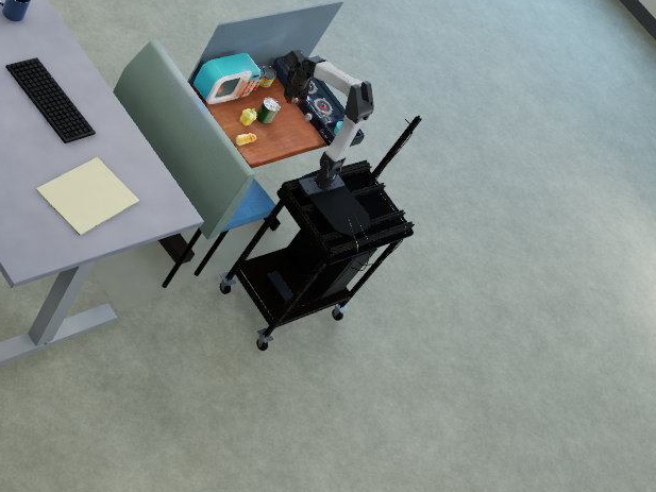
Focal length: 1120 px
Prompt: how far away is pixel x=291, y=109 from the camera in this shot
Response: 448 cm

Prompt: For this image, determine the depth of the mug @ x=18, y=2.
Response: 392 cm

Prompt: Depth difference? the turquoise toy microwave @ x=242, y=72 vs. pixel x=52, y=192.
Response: 62 cm

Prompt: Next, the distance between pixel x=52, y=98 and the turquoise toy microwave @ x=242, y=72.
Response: 75 cm

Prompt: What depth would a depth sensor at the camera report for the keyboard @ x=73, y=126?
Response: 380 cm

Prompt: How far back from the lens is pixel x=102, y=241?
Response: 359 cm

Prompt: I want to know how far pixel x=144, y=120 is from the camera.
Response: 429 cm

